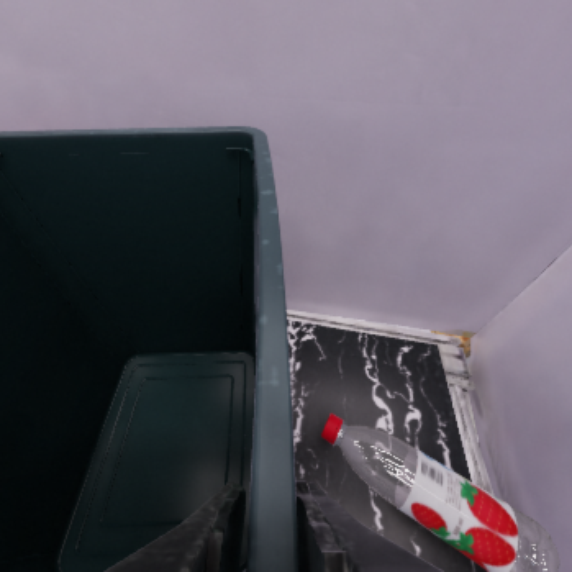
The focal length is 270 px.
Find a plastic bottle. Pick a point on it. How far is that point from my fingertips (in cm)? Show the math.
Where the fingertips would meet: pixel (267, 467), depth ≈ 8.5 cm
Plastic bottle: pixel (502, 548), depth ≈ 25.7 cm
Ahead = object depth - fingertip depth = 25.7 - 8.5 = 17.2 cm
Right of the fingertips ≈ 21.9 cm
Down from the fingertips ≈ 20.8 cm
Straight-line distance = √(ahead² + right² + down²) = √(17.2² + 21.9² + 20.8²) = 34.8 cm
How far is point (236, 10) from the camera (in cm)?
26.0
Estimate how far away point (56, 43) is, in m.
0.30
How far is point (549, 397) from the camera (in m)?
0.32
